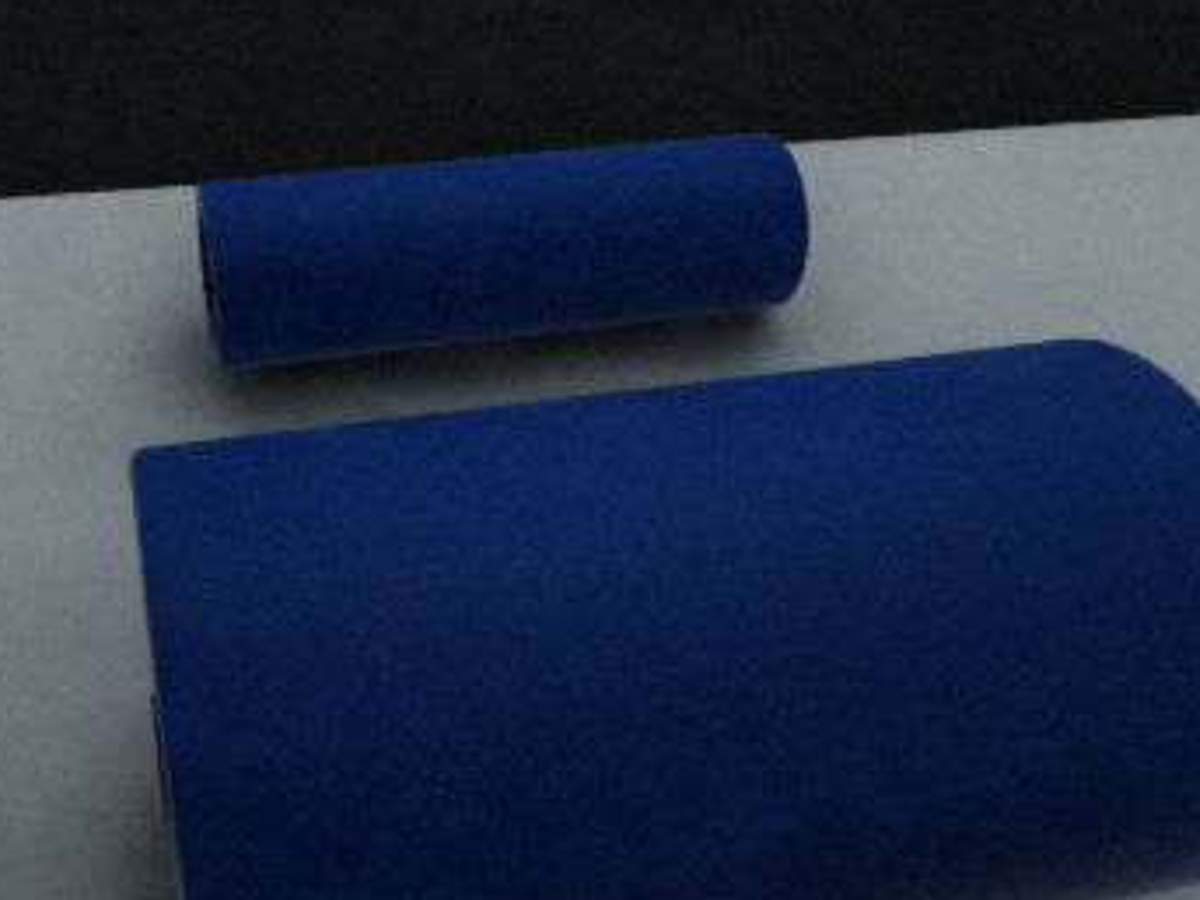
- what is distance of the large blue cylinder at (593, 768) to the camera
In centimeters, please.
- about 7.3 centimetres
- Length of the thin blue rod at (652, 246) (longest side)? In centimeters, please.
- about 5.0 centimetres
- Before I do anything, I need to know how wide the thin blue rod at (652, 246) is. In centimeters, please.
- about 1.5 centimetres
